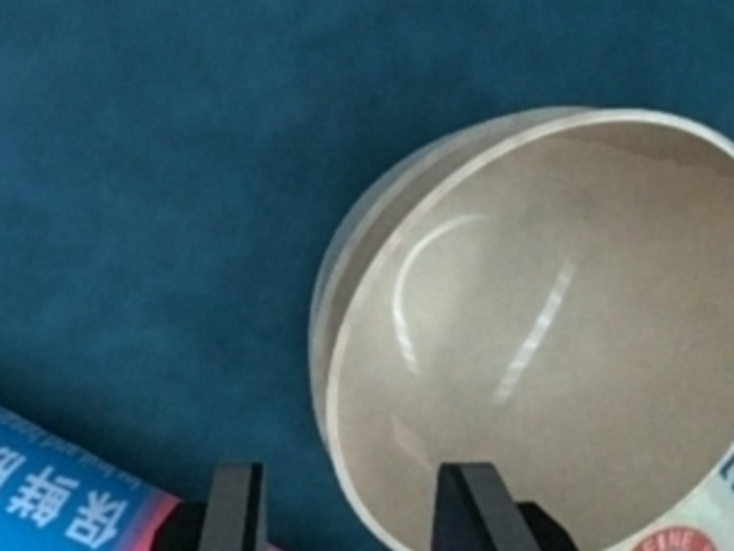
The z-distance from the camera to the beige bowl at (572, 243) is 7 inches.
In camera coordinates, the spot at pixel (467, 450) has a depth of 7 inches.
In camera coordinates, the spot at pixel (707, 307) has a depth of 7 inches.
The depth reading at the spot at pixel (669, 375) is 7 inches.
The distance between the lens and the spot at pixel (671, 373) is 7 inches.
